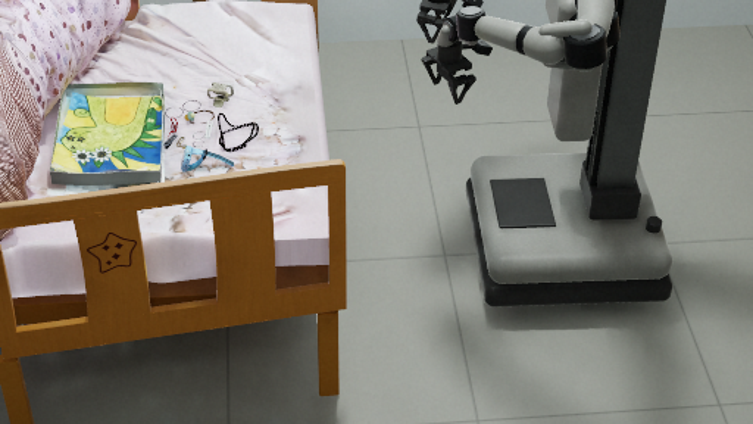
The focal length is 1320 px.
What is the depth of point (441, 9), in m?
3.169
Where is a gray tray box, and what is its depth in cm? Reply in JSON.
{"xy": [128, 90], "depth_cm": 338.4}
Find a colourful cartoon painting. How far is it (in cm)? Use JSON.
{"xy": [91, 149], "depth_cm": 321.1}
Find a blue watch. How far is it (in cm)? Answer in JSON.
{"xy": [184, 161], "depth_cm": 313.4}
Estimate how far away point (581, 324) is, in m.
3.454
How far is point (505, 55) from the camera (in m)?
4.426
